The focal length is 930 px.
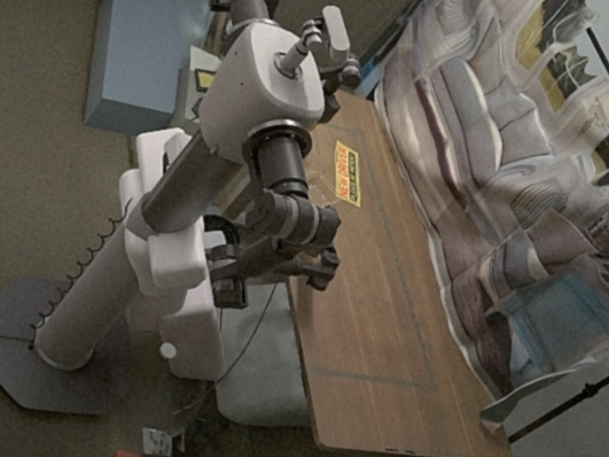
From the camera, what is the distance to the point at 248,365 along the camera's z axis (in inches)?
142.05

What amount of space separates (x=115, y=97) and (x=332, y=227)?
1985mm

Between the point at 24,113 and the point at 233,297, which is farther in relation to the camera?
the point at 24,113

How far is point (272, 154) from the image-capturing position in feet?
7.194

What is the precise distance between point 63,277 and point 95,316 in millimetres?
546

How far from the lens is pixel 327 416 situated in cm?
258.8

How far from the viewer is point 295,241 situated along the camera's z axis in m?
2.123

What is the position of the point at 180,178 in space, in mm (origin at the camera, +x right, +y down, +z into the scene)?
(-338, -136, 2525)

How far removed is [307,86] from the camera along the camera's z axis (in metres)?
2.297

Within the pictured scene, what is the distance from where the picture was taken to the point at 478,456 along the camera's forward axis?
284.2cm

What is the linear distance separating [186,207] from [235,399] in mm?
1175

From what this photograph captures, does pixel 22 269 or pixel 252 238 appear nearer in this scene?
pixel 22 269

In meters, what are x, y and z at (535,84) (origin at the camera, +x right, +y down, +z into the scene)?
(0.763, -0.476, 3.065)

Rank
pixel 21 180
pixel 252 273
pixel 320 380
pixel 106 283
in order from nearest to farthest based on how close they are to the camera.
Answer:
pixel 252 273
pixel 320 380
pixel 106 283
pixel 21 180

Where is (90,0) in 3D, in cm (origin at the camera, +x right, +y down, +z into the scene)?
(-103.6, -109.9, 442.7)

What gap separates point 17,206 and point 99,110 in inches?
23.58

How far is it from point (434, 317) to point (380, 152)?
0.711 meters

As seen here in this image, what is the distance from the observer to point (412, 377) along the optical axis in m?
2.875

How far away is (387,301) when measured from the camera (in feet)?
9.882

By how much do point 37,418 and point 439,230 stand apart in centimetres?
150.3

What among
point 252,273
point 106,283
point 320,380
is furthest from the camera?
point 106,283

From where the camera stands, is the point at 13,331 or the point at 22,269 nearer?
the point at 13,331

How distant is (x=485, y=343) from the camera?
3.011 meters
